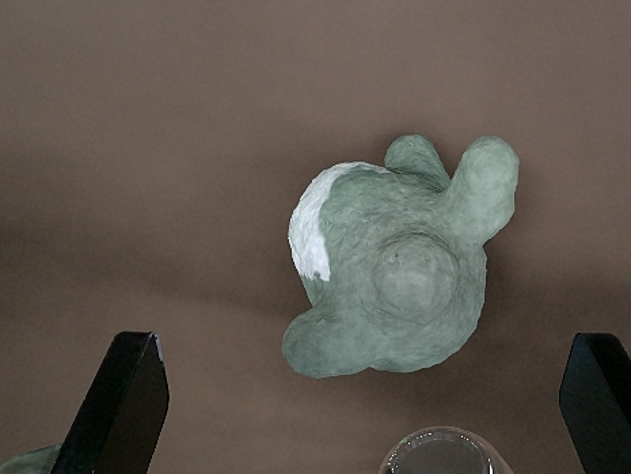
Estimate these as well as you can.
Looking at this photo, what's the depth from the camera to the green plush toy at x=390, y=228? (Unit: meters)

Approximately 0.178 meters.

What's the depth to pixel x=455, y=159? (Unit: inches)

It's about 9.6 inches away.

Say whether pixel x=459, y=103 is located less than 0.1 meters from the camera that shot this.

Nope.

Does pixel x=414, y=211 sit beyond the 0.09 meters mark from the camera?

Yep.

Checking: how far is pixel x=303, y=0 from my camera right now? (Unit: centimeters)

I'd estimate 22.8 centimeters.

